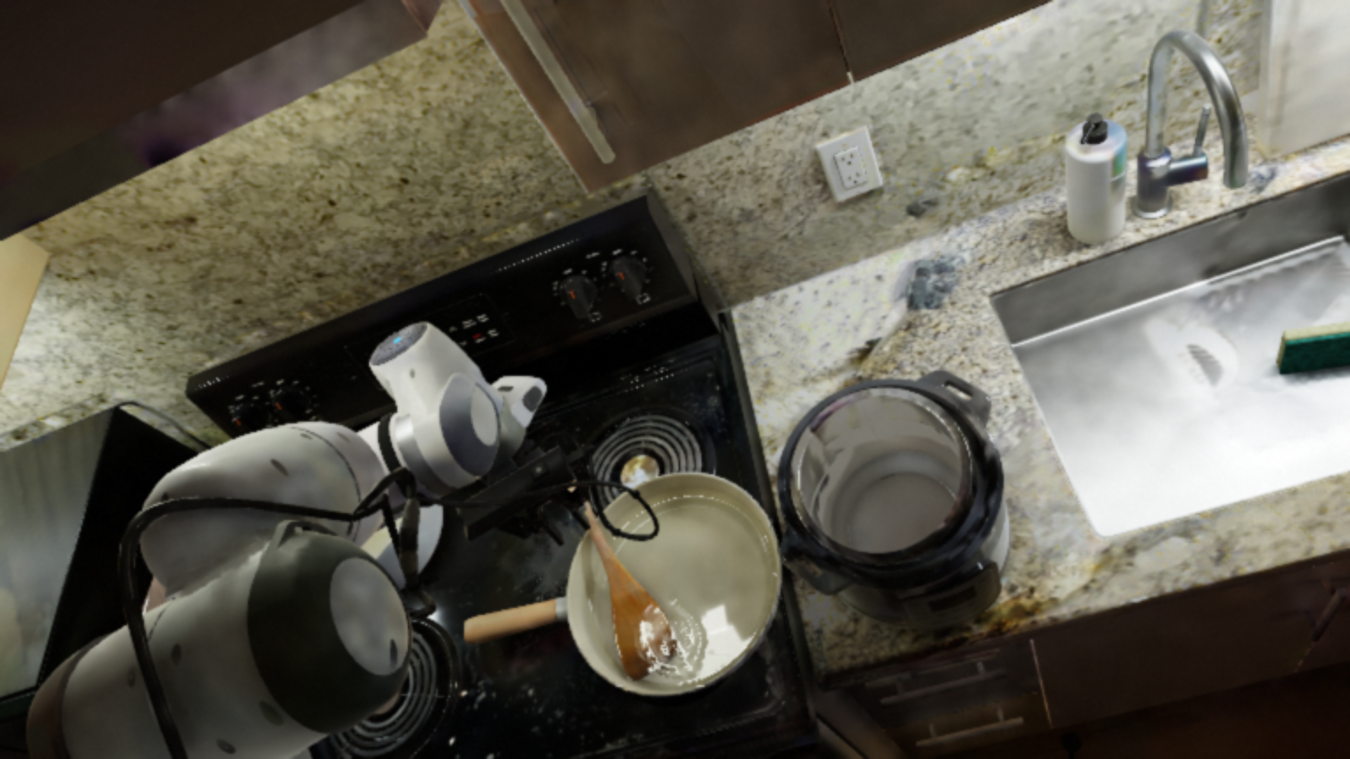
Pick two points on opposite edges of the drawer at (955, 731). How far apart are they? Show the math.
Real size ~ 25.6 cm
Opposite edges: (898, 745), (1045, 710)
Size in the image = sqrt((1045 - 898)**2 + (745 - 710)**2) = 151 px
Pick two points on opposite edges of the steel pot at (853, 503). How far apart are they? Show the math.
Real size ~ 20.0 cm
Opposite edges: (789, 476), (972, 476)
Size in the image = 972 - 789 = 183 px
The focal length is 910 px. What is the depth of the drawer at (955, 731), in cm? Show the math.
Distance from the camera = focal length * real size / size in the image = 910 * 25.6 / 151 = 154.3 cm
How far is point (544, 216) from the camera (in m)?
1.27
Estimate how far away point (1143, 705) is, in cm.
160.7
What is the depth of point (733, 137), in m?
1.20
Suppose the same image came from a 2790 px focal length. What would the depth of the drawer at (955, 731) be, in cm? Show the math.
Distance from the camera = focal length * real size / size in the image = 2790 * 25.6 / 151 = 473.0 cm
